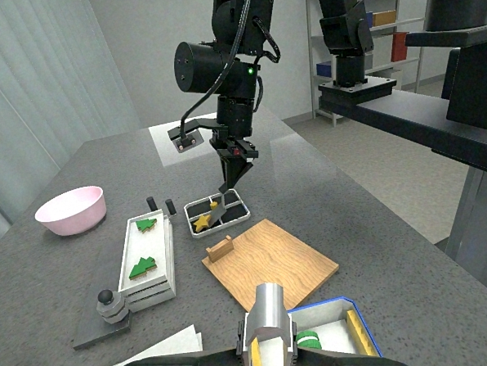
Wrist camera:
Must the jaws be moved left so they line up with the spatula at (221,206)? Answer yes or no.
Yes.
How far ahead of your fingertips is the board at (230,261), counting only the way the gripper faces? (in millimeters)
239
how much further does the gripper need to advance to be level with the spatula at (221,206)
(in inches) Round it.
13
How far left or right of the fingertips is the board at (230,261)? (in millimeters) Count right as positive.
-59
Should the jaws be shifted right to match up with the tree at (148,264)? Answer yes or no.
No.
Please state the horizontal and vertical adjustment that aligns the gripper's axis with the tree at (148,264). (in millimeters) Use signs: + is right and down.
[-168, -21]
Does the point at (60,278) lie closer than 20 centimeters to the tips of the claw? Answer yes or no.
No.
